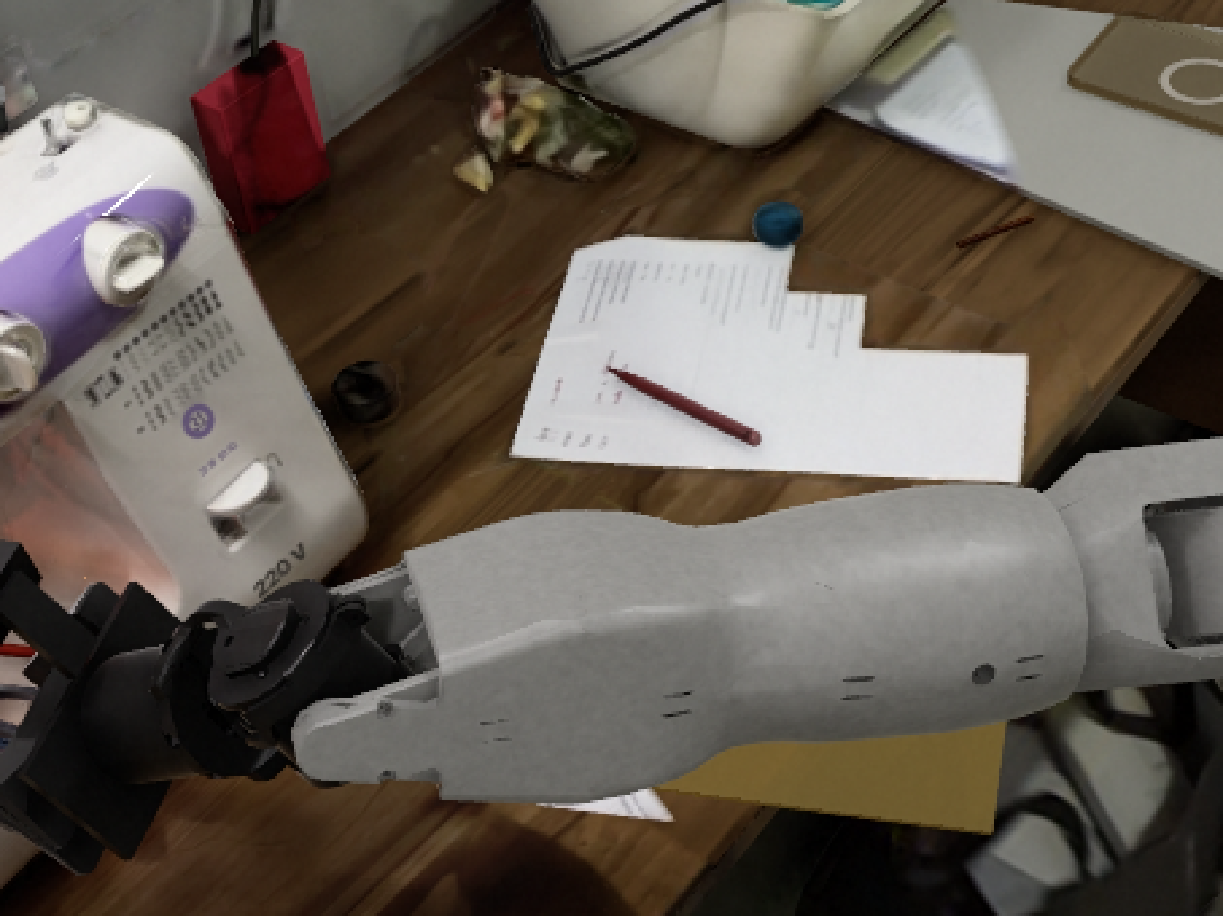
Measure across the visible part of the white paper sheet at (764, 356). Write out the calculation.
Actual size: about 29.7 cm
Edge pixels: (544, 345), (1028, 371)
Apparent size = sqrt((1028 - 544)^2 + (371 - 345)^2) = 485 px
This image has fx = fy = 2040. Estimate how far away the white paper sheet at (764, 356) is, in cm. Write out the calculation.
Depth = focal length * actual size / apparent size = 2040 * 29.7 / 485 = 124.9 cm
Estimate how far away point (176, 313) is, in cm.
100.6
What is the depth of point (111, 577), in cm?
103.1
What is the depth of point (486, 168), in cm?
142.6
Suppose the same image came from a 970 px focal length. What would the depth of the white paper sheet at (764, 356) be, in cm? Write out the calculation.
Depth = focal length * actual size / apparent size = 970 * 29.7 / 485 = 59.4 cm
